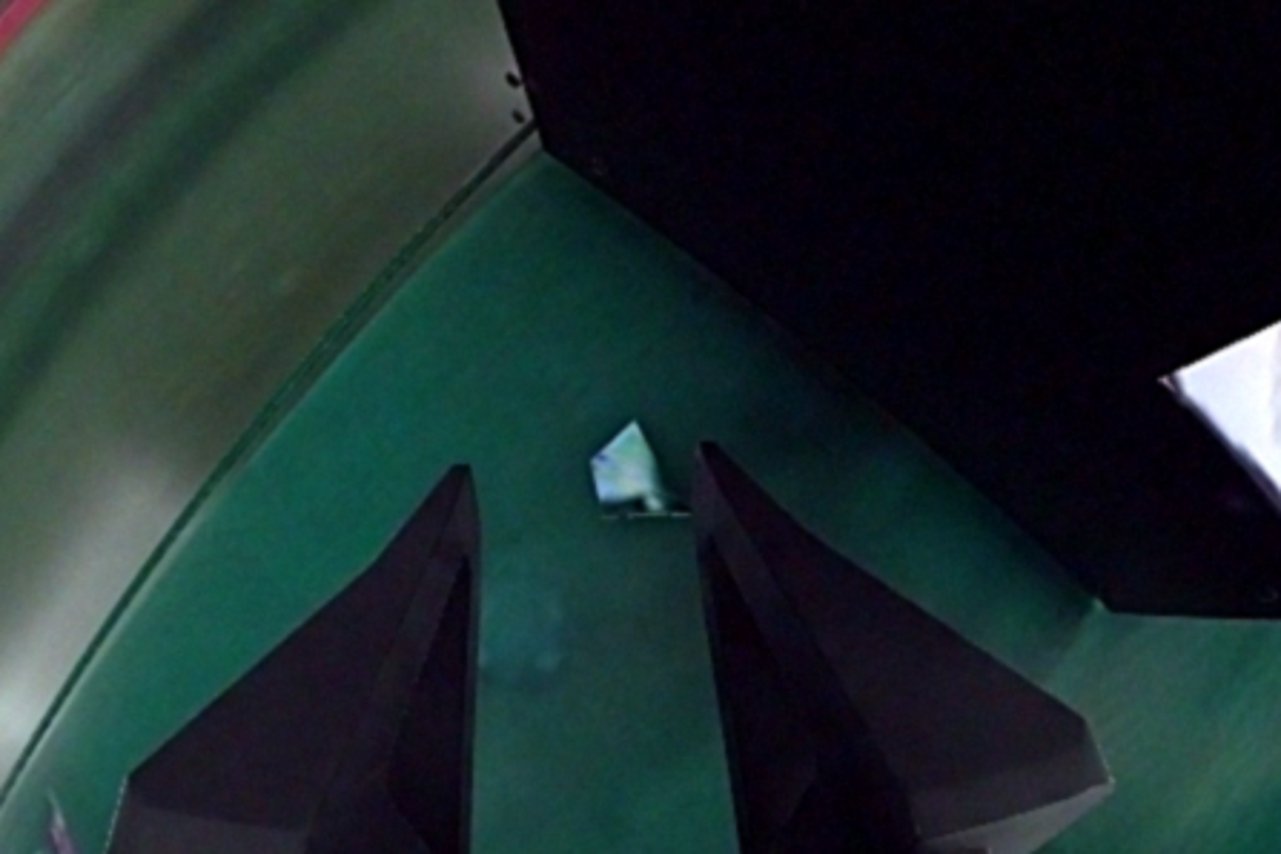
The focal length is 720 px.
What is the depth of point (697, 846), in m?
0.143
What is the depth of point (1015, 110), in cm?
6.3
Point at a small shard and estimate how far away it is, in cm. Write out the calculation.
Position in the image: (640, 480)
Opposite edges: (602, 506), (661, 468)
Apparent span = sqrt((661 - 602)^2 + (506 - 468)^2) = 70 px
Actual span: about 1.6 cm
Depth = focal length * actual span / apparent span = 720 * 1.6 / 70 = 16.5 cm
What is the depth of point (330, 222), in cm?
18.9
